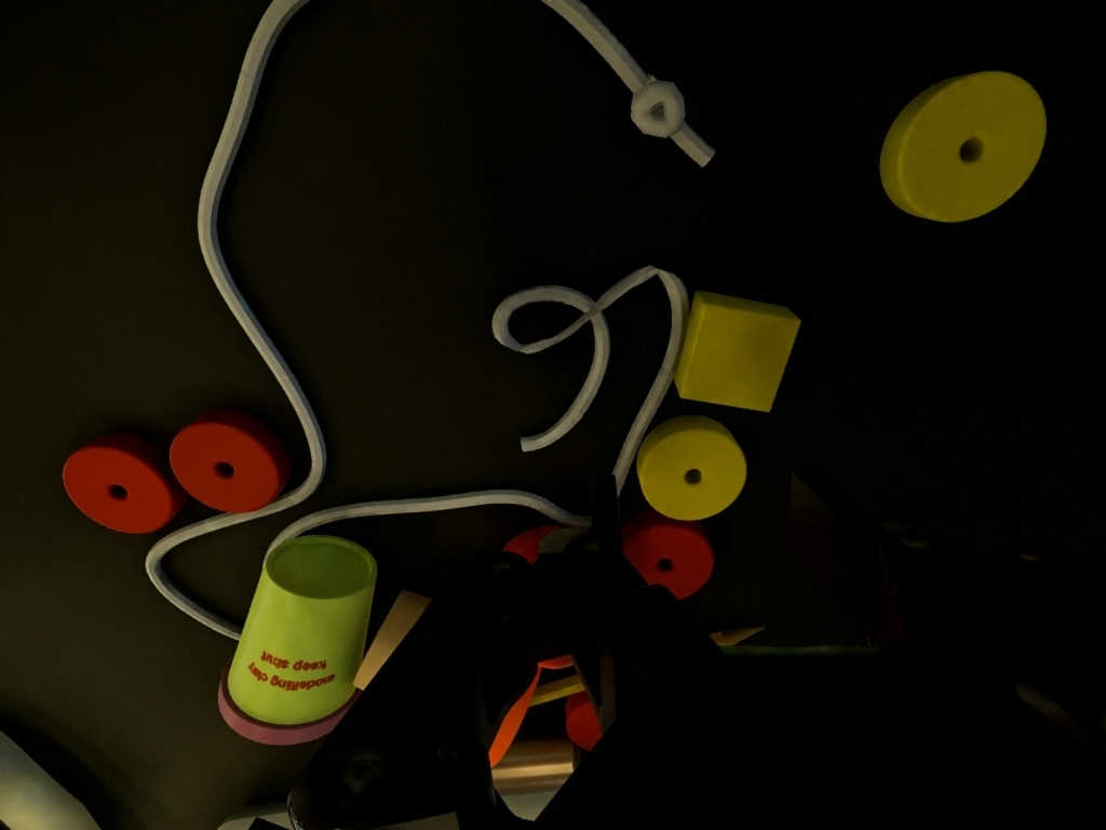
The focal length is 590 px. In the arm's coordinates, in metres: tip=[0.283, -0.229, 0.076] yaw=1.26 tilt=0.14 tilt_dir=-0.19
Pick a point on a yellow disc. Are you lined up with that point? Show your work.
Yellow disc: pixel (971, 122)
Where the gripper would land: (687, 463)
Offset right in the picture ≈ 0.063 m
Offset up in the picture ≈ 0.094 m
Picture right, in the arm's axes = (cos(yaw), sin(yaw)) = (cos(1.26), sin(1.26)) = (0.306, 0.952)
Picture up, in the arm's axes = (-sin(yaw), cos(yaw)) = (-0.952, 0.306)
Move = offset right * picture right + offset up * picture up = 0.063 * (0.306, 0.952) + 0.094 * (-0.952, 0.306) = (-0.070, 0.089) m
Target = tip + move = (0.283, -0.229) + (-0.070, 0.089) = (0.213, -0.140) m
Distance to move = sqrt((-0.070)^2 + 0.089^2) = 0.113 m
Lined up (within 0.02 m)? 0.113 >= 0.02, so no
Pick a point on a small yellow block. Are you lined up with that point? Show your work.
Small yellow block: pixel (729, 344)
Where the gripper would land: (687, 463)
Offset right in the picture ≈ 0.009 m
Offset up in the picture ≈ 0.041 m
Picture right, in the arm's axes = (cos(yaw), sin(yaw)) = (cos(1.26), sin(1.26)) = (0.306, 0.952)
Picture up, in the arm's axes = (-sin(yaw), cos(yaw)) = (-0.952, 0.306)
Move = offset right * picture right + offset up * picture up = 0.009 * (0.306, 0.952) + 0.041 * (-0.952, 0.306) = (-0.036, 0.021) m
Target = tip + move = (0.283, -0.229) + (-0.036, 0.021) = (0.247, -0.208) m
Distance to move = sqrt((-0.036)^2 + 0.021^2) = 0.042 m
Lined up (within 0.02 m)? 0.042 >= 0.02, so no
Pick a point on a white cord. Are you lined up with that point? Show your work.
White cord: pixel (210, 236)
Where the gripper would land: (687, 463)
Offset right in the picture ≈ -0.135 m
Offset up in the picture ≈ 0.075 m
Picture right, in the arm's axes = (cos(yaw), sin(yaw)) = (cos(1.26), sin(1.26)) = (0.306, 0.952)
Picture up, in the arm's axes = (-sin(yaw), cos(yaw)) = (-0.952, 0.306)
Move = offset right * picture right + offset up * picture up = -0.135 * (0.306, 0.952) + 0.075 * (-0.952, 0.306) = (-0.113, -0.106) m
Target = tip + move = (0.283, -0.229) + (-0.113, -0.106) = (0.170, -0.335) m
Distance to move = sqrt((-0.113)^2 + (-0.106)^2) = 0.155 m
Lined up (within 0.02 m)? 0.155 >= 0.02, so no
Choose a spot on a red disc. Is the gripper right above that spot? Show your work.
Red disc: pixel (120, 484)
Where the gripper would land: (687, 463)
Offset right in the picture ≈ -0.187 m
Offset up in the picture ≈ -0.001 m
Picture right, in the arm's axes = (cos(yaw), sin(yaw)) = (cos(1.26), sin(1.26)) = (0.306, 0.952)
Picture up, in the arm's axes = (-sin(yaw), cos(yaw)) = (-0.952, 0.306)
Move = offset right * picture right + offset up * picture up = -0.187 * (0.306, 0.952) + (-0.001) * (-0.952, 0.306) = (-0.056, -0.178) m
Target = tip + move = (0.283, -0.229) + (-0.056, -0.178) = (0.227, -0.407) m
Distance to move = sqrt((-0.056)^2 + (-0.178)^2) = 0.187 m
Lined up (within 0.02 m)? 0.187 >= 0.02, so no
